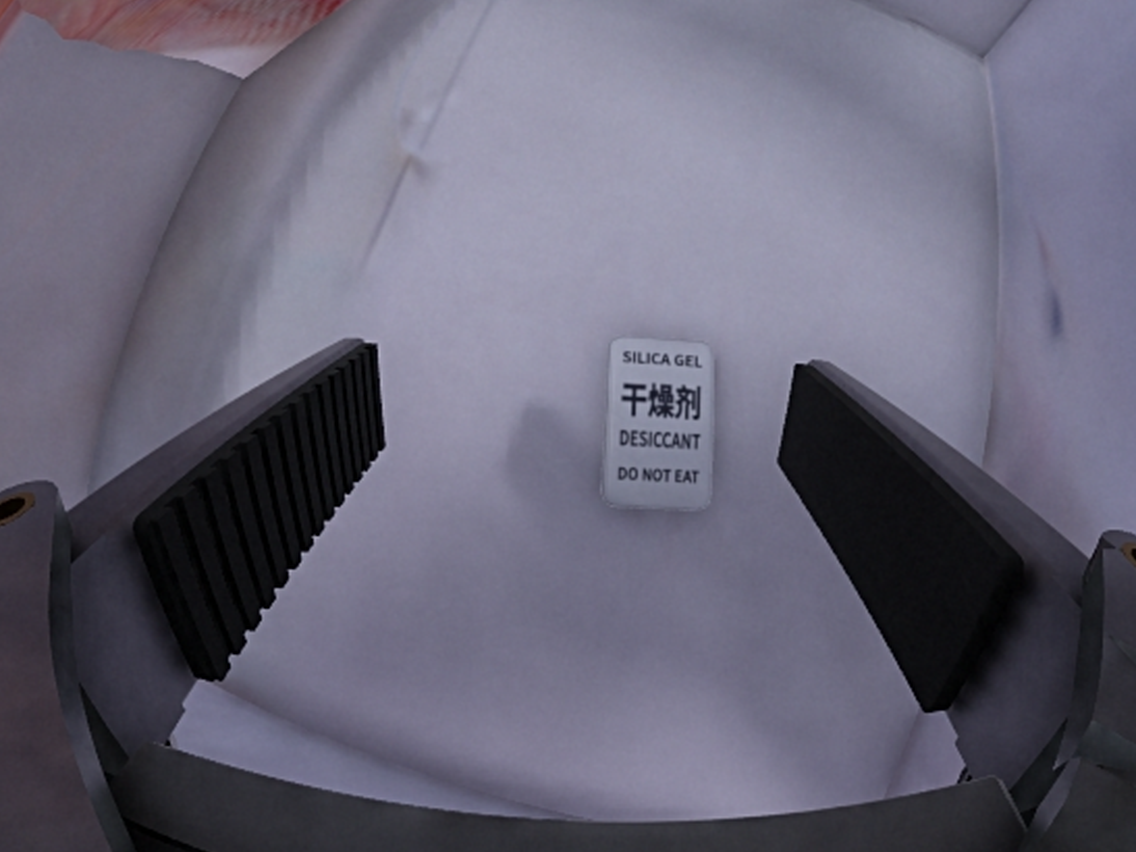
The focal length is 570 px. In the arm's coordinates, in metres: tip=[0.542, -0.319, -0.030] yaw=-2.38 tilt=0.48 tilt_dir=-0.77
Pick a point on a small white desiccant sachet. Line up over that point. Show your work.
Small white desiccant sachet: pixel (653, 466)
Where the gripper would land: (586, 405)
Gap right in the picture ≈ 0.018 m
Gap up in the picture ≈ -0.016 m
Picture right, in the arm's axes = (cos(yaw), sin(yaw)) = (cos(-2.38), sin(-2.38)) = (-0.724, -0.690)
Picture up, in the arm's axes = (-sin(yaw), cos(yaw)) = (0.690, -0.724)
Move = gap right × picture right + gap up × picture up = 0.018 × (-0.724, -0.690) + (-0.016) × (0.690, -0.724) = (-0.024, -0.001) m
Target = tip + move = (0.542, -0.319) + (-0.024, -0.001) = (0.518, -0.320) m
Length of the move = √((-0.024)² + (-0.001)²) = 0.024 m
Lined up before the move (within 0.02 m)? 0.024 ≥ 0.02, so no
